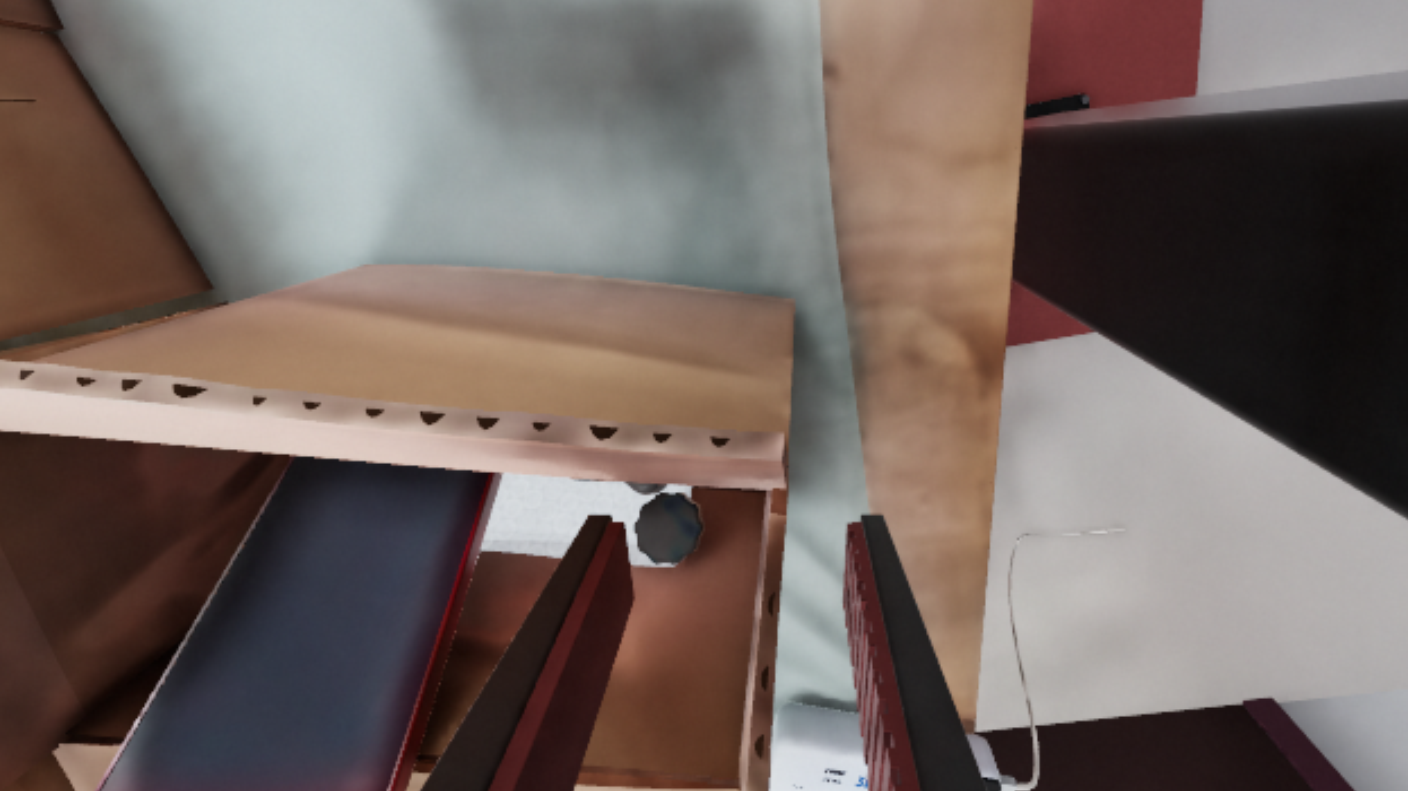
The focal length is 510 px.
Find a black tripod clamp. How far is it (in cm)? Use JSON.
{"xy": [674, 516], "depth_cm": 22.1}
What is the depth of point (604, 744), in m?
0.16
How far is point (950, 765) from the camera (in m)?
0.06
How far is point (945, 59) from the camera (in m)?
0.21
